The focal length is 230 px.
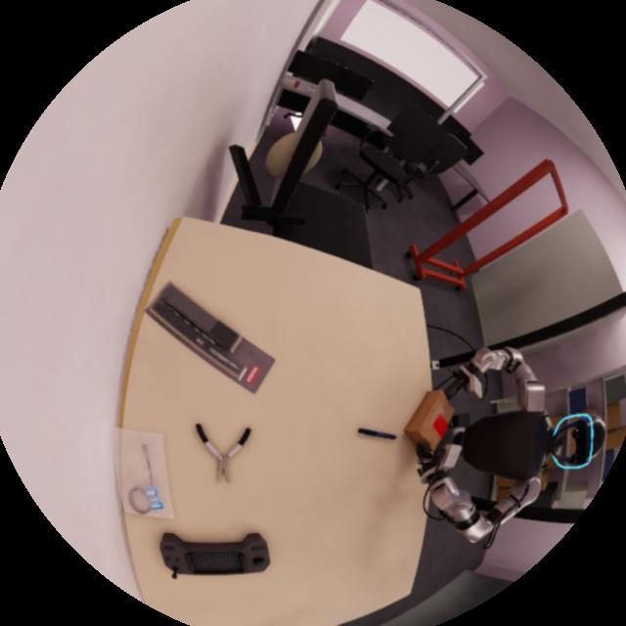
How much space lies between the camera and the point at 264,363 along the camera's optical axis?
0.46 metres

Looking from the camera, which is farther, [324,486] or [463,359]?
[463,359]

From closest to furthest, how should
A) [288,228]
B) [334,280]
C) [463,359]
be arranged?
[334,280] → [288,228] → [463,359]

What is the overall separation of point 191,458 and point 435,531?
91.63 inches

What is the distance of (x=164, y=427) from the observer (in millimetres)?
330

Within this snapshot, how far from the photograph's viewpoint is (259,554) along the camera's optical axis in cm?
26.7

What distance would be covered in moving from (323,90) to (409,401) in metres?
0.98

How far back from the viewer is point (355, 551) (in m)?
0.35

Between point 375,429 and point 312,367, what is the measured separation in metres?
0.23

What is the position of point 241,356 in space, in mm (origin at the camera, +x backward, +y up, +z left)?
(-441, -87, 143)

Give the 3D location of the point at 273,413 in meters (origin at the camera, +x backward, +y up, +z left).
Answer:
(-0.427, -0.199, 0.079)

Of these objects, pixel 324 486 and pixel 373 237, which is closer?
pixel 324 486

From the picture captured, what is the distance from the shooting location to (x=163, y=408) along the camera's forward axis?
343 millimetres

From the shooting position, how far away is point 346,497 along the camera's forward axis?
0.41 meters

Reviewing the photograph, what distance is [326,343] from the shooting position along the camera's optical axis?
1.738ft

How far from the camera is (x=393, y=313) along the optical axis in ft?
2.15

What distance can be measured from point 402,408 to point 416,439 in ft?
0.32
